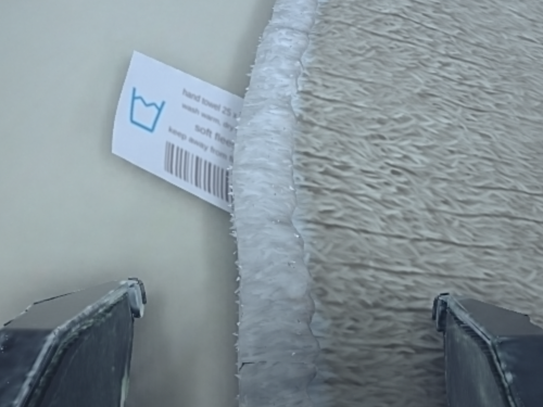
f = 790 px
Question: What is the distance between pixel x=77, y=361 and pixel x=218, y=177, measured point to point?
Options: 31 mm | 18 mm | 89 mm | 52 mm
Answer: 52 mm

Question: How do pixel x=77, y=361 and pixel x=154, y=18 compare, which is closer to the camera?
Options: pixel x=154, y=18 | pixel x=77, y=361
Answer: pixel x=77, y=361

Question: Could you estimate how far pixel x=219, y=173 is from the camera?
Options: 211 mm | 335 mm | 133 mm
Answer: 133 mm

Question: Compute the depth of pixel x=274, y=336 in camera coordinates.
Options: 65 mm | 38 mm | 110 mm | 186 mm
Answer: 110 mm

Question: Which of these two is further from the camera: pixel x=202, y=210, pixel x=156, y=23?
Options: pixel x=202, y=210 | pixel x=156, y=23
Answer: pixel x=156, y=23

